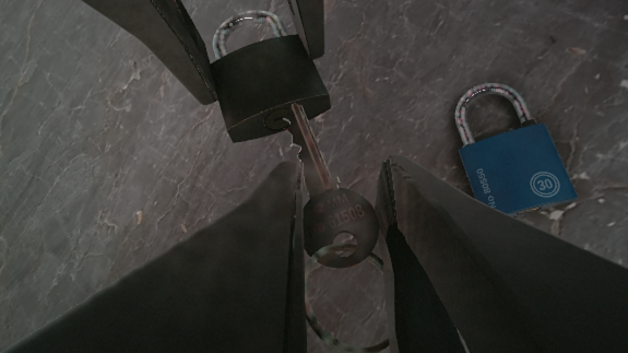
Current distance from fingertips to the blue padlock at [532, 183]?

12.6cm

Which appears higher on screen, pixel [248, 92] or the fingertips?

pixel [248, 92]

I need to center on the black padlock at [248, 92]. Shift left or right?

left

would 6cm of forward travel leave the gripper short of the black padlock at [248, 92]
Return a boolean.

false

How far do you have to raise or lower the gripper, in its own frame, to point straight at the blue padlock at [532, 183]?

down by 4.8cm

